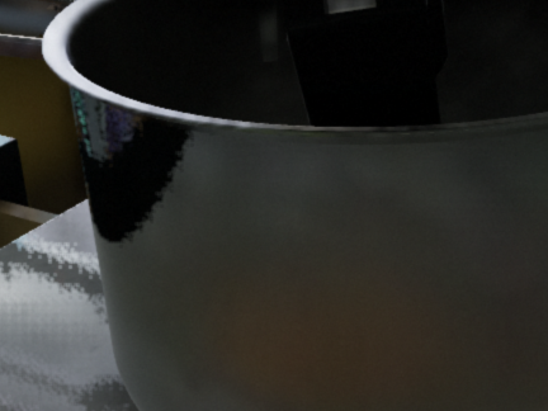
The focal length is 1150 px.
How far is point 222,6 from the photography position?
35.7cm

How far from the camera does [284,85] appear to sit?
0.376m

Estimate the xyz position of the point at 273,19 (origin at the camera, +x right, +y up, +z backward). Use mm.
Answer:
(-1, 58, -366)

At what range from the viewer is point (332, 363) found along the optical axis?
242mm

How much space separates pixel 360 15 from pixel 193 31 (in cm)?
13.8

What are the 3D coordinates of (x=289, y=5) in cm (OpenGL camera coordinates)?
(0.3, 3.8, -22.4)

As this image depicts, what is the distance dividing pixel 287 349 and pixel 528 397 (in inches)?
2.07

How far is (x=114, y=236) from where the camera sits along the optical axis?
26.9 cm

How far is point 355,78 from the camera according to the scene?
0.232 m

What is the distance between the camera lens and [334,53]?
0.227 m

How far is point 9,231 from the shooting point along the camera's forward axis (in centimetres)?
61.6

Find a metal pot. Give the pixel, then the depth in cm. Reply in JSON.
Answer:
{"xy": [330, 269], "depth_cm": 23.2}

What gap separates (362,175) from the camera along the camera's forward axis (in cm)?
22.1
